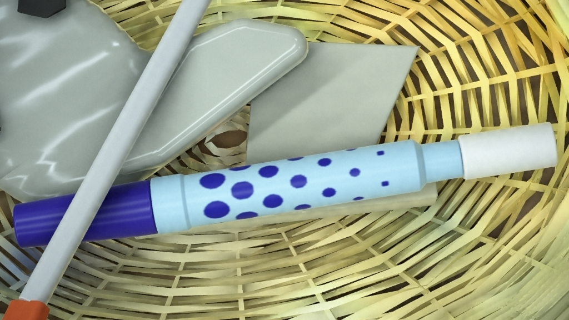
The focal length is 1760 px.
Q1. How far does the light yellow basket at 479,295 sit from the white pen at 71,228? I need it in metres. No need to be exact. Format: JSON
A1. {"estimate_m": 0.11}

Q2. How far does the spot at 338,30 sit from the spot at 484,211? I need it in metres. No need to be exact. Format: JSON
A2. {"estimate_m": 0.07}

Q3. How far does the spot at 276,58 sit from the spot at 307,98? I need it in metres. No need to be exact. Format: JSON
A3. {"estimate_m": 0.02}

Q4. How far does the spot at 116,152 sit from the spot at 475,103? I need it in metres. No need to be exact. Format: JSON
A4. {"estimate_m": 0.10}

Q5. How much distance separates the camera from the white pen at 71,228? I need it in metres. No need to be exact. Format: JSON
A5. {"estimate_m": 0.45}

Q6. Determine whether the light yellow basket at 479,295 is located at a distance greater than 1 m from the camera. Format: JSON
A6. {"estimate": false}

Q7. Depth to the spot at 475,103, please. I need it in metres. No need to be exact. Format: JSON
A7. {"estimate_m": 0.49}

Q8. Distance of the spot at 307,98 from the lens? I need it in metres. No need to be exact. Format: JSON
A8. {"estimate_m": 0.49}

